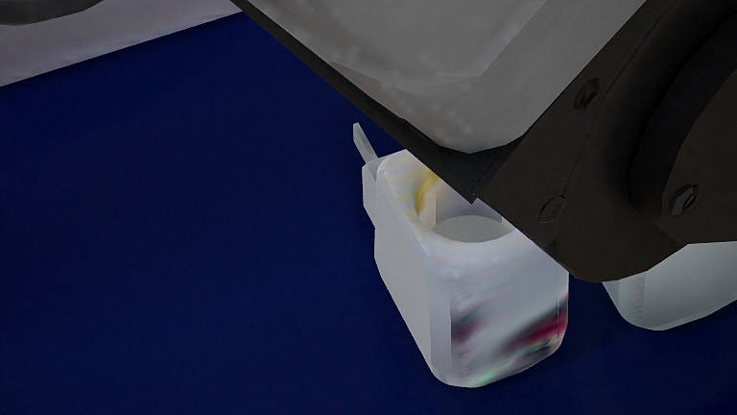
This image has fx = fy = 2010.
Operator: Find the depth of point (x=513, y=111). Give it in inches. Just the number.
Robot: 8.5
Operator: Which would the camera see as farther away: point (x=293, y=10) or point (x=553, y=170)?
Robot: point (x=553, y=170)
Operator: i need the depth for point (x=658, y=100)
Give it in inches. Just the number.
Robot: 9.3
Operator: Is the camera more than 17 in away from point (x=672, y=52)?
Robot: no
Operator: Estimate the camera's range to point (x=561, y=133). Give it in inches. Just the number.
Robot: 8.9
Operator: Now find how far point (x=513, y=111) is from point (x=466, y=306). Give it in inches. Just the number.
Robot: 9.0
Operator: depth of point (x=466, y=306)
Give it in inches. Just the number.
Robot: 17.4
